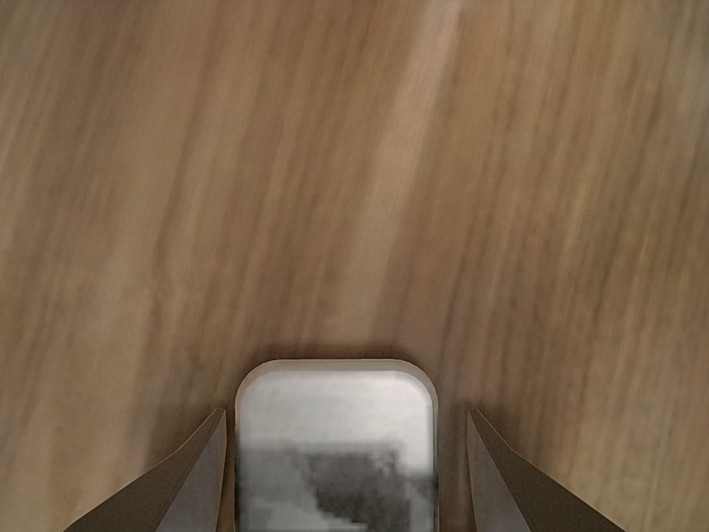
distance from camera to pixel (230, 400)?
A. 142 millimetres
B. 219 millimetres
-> B.
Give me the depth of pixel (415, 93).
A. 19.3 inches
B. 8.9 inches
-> B.
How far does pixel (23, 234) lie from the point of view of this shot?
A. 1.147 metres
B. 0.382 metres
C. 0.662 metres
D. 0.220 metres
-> D.
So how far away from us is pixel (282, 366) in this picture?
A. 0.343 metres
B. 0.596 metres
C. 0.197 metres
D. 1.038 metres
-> C.
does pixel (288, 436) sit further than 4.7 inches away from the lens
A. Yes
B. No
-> A.
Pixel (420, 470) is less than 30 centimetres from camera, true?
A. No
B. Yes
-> B.
